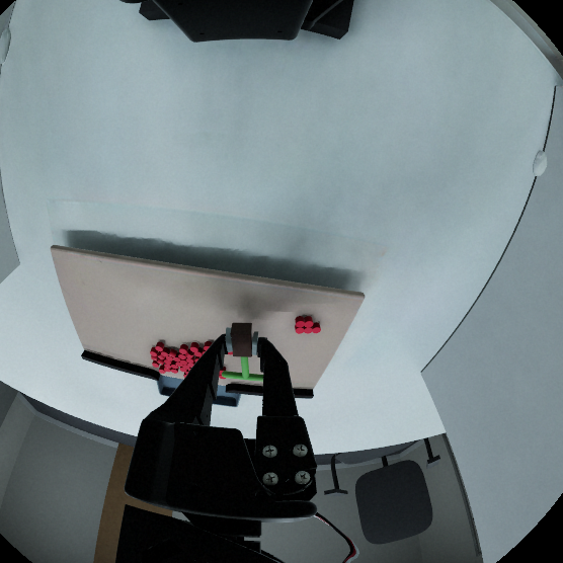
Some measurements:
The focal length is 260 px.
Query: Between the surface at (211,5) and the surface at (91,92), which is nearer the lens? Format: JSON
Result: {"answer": "surface at (211,5)"}
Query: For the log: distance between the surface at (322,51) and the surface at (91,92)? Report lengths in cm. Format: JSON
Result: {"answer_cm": 12.7}
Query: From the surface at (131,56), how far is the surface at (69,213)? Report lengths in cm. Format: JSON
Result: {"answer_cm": 10.8}
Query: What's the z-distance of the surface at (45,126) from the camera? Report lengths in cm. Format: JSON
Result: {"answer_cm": 8.7}
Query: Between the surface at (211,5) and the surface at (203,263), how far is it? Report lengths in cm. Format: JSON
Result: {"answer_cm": 13.8}
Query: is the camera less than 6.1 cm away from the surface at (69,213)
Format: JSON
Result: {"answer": false}
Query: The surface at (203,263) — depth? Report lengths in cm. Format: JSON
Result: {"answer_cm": 15.5}
